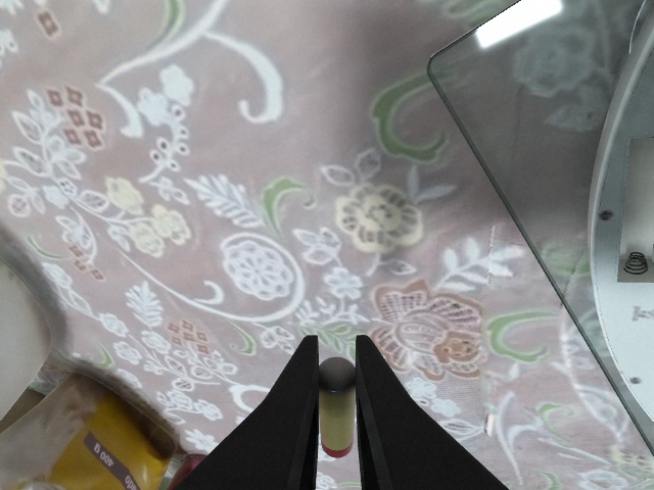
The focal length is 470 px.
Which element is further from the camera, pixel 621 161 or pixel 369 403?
pixel 621 161

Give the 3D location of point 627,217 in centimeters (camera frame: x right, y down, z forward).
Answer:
(9.5, -0.9, 14.9)

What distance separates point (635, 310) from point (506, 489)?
12.3cm

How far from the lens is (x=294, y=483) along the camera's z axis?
68mm

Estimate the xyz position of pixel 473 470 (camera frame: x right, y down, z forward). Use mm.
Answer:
(19, 30, 62)

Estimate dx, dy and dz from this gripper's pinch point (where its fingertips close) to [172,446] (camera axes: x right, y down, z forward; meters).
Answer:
(-0.126, 0.134, 0.257)

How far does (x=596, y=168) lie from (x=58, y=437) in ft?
1.123

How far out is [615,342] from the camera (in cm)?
16.3

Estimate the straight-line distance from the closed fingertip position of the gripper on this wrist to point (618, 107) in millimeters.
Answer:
97

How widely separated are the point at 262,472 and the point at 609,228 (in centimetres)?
12.6

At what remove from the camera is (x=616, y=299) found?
0.502 ft

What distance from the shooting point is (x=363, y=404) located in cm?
9.3

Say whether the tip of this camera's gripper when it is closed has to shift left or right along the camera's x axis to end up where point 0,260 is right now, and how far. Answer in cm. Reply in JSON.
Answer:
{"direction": "left", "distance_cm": 20.8}

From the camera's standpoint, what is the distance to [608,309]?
156 mm

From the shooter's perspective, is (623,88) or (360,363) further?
(623,88)

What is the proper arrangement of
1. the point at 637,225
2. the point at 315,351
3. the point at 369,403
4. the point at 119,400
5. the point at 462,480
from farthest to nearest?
the point at 119,400 → the point at 637,225 → the point at 315,351 → the point at 369,403 → the point at 462,480

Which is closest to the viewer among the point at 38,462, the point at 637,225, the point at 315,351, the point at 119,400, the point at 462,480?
the point at 462,480

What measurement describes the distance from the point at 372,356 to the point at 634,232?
10.6 centimetres

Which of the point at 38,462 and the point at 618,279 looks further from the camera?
the point at 38,462

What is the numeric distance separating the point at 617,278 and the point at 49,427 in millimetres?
339

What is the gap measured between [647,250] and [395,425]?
125 mm

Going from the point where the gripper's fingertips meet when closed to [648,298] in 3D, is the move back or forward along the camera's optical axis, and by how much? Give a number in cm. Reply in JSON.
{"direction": "forward", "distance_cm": 3.1}

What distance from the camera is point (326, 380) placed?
11.7 centimetres

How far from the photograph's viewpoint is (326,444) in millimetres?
141

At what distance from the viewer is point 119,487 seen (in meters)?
0.317

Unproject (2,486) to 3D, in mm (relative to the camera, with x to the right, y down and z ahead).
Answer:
(-191, 143, 278)

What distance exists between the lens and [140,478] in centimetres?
33.4
